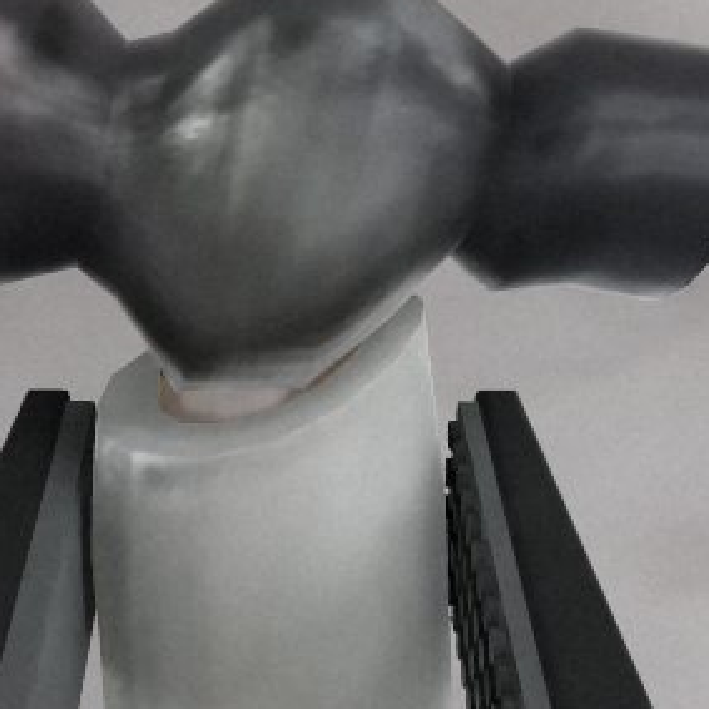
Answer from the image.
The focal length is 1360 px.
[request] How much distance separates the camera from pixel (126, 139)? Give it in cm. Return JSON.
[reply] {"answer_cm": 11.7}
[request] Quick one: depth of pixel (98, 214)? Give it in cm. Return JSON.
[reply] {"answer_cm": 11.8}
[request] Taking depth into account, what's the distance between pixel (126, 139) and pixel (3, 672)? Give it in cm. Return JSON.
[reply] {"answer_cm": 4.6}
[request] Looking at this photo, is pixel (3, 672) farther from the camera than pixel (439, 562)? Return JSON.
[reply] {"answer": false}
